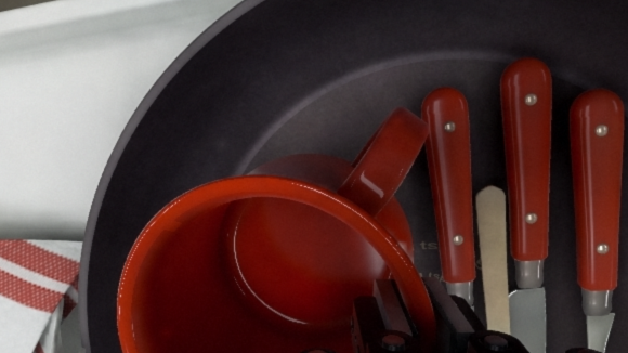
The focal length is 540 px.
Q1. How would you describe where the knife at pixel (528, 152) is, relative to the fingers, on all three gripper axes?
[a] right by 0.065 metres; up by 0.037 metres; forward by 0.068 metres [b] right by 0.065 metres; down by 0.037 metres; forward by 0.068 metres [c] left by 0.065 metres; up by 0.037 metres; forward by 0.068 metres [d] left by 0.065 metres; down by 0.037 metres; forward by 0.068 metres
A1. a

Q2. What's the sideways correction so the jaws line up with the wooden utensil at pixel (495, 303)?
[a] right by 0.058 metres [b] left by 0.058 metres
A2. a

Q3. How far must the end effector move forward until its tips are level with the wooden utensil at pixel (495, 303)?
[a] 0.142 metres [b] 0.071 metres [c] 0.035 metres [d] 0.018 metres
A3. b

